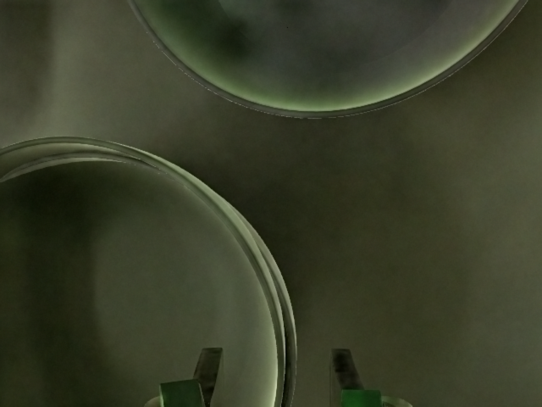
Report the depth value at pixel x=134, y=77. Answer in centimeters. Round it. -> around 28 cm
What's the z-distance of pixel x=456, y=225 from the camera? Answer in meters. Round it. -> around 0.26 m
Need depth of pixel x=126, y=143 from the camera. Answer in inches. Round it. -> around 11 in
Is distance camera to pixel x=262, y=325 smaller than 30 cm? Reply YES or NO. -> YES
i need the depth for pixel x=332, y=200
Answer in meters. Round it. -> around 0.27 m
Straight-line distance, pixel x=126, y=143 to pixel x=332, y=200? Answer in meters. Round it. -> around 0.11 m
